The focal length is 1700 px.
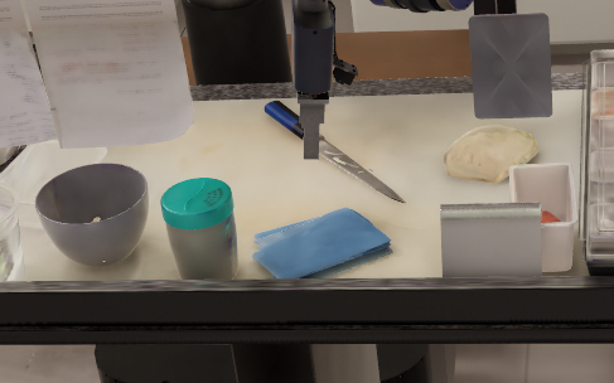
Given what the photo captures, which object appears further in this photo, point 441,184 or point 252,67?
point 252,67

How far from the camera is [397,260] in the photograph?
207.3 cm

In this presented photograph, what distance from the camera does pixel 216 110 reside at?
245.7cm

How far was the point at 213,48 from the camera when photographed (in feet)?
8.74

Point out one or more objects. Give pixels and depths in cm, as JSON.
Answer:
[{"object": "pale beige food", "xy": [473, 148], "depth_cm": 221.2}, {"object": "silver knife", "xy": [337, 155], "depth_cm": 229.4}, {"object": "grey bowl", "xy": [122, 193], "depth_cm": 219.0}, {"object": "shaker jar", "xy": [192, 258], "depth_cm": 203.4}, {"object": "folded blue cloth", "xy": [285, 247], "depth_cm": 210.3}]

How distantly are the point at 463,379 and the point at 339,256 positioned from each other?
1337 millimetres

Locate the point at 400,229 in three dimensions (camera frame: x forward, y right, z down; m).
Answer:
(2.130, 0.117, 0.048)

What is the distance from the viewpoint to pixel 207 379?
9.126 feet

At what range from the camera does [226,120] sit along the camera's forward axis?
242.7 cm

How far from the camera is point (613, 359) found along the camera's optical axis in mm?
3349

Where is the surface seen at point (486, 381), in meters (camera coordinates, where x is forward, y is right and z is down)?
(3.337, 0.352, 0.373)

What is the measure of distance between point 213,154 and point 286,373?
16.26 inches

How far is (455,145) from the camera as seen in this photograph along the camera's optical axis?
2221mm

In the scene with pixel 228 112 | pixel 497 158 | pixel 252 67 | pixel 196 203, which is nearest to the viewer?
pixel 196 203

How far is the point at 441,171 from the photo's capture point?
88.13 inches

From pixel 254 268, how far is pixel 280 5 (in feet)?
2.33

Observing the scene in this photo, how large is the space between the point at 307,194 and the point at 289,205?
0.110 ft

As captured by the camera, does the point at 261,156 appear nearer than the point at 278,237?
No
